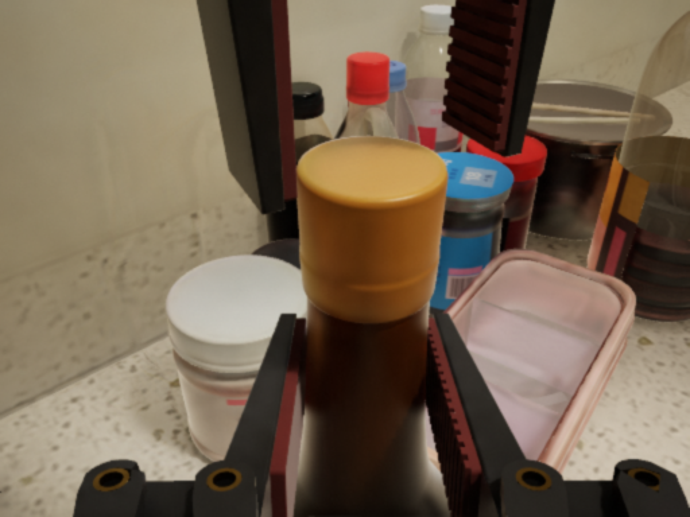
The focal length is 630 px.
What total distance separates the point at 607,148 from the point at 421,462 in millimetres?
492

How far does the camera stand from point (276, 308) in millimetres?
378

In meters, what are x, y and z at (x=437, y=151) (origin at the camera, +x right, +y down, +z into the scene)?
(0.085, -0.099, 0.577)

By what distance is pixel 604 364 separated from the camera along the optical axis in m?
0.40

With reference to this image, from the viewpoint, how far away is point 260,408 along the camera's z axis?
0.451 ft

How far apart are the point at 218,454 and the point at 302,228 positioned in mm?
313

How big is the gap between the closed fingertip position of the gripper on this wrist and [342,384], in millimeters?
32

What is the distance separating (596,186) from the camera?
61.2cm

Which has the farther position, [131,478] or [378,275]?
[378,275]

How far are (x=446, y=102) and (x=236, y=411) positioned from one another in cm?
28.1

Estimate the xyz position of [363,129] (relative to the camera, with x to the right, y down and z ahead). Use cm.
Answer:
(1.3, -9.1, 44.2)

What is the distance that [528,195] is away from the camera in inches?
22.68

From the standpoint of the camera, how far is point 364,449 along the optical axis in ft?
0.55

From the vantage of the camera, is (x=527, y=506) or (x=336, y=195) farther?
(x=336, y=195)

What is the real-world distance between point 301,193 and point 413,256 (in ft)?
0.09

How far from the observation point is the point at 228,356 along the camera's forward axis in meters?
0.36

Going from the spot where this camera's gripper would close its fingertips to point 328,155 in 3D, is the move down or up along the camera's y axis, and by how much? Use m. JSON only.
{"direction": "up", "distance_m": 0.051}

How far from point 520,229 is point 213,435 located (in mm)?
347

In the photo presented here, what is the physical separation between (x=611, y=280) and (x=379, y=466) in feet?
1.18

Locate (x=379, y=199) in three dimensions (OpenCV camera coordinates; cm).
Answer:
(0.7, -1.2, 12.5)

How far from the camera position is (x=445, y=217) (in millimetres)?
501

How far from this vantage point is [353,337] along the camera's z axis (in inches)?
5.77

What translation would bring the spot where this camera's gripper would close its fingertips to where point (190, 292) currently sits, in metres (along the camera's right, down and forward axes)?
(-0.102, -0.006, 0.205)

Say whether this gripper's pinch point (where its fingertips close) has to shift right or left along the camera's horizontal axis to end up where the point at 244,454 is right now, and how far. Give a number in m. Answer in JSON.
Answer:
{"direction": "left", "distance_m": 0.025}

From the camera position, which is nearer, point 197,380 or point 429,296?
point 429,296

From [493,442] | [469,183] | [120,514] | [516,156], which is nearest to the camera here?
[120,514]

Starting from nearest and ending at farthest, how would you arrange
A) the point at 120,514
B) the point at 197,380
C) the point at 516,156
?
the point at 120,514, the point at 197,380, the point at 516,156
